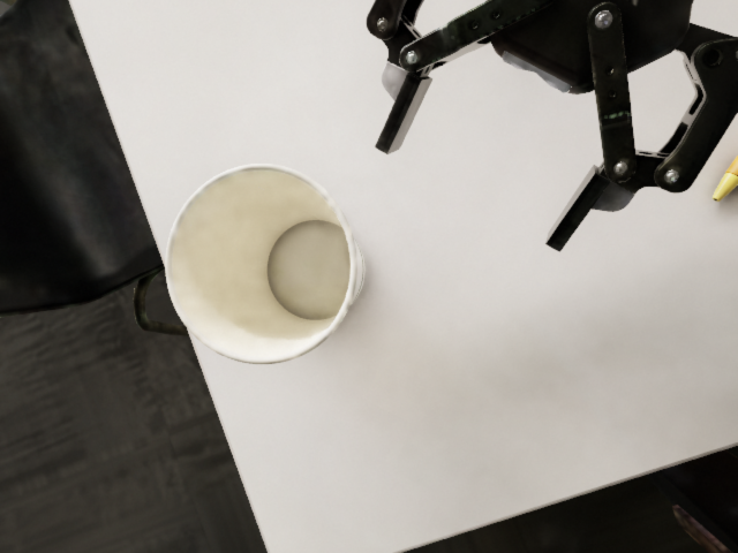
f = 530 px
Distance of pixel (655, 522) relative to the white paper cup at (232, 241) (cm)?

103.5 cm

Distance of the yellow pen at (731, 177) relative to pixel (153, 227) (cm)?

35.4 cm

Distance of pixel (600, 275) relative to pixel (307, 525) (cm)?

24.0 cm

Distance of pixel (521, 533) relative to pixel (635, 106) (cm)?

93.2 cm

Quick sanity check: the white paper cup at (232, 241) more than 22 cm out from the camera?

yep

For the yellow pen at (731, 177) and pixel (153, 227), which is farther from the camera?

pixel (153, 227)

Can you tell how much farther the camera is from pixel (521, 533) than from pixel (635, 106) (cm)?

70.5 cm

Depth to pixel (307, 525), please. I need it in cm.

34.1 cm

